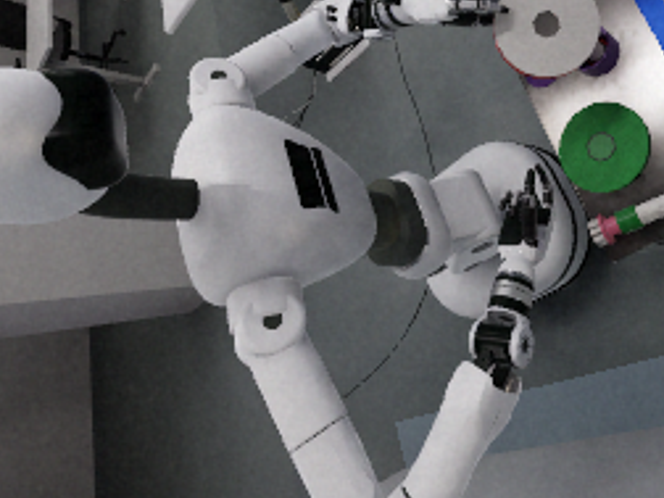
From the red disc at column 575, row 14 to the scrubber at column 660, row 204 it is 0.282m.
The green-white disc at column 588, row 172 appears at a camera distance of 0.632m.
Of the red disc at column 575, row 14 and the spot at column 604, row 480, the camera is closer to the red disc at column 575, row 14.
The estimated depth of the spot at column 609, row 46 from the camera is 0.563m.
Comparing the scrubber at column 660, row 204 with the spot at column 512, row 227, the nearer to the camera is the scrubber at column 660, row 204.
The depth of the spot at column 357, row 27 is 0.734m.
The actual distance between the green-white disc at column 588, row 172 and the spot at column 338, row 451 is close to 0.509m.
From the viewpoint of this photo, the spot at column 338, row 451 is 0.639m away.
